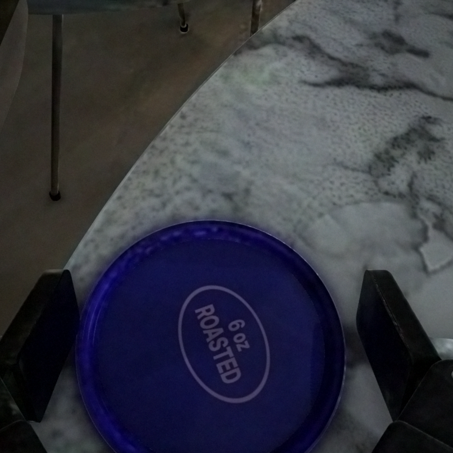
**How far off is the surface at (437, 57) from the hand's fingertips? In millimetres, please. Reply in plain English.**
Straight-line range from the fingertips to the surface at (437, 57): 169 mm.

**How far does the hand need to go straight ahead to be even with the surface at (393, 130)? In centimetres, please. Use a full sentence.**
The axial distance from the jaws to the surface at (393, 130) is 8 cm.

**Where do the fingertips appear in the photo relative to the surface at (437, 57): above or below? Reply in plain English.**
The fingertips appear below the surface at (437, 57) in the photo.

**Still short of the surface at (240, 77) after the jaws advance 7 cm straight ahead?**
yes

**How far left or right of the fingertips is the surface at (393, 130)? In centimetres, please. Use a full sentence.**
Seen from the wrist camera, the surface at (393, 130) is offset from the fingertips by 8 cm to the right.

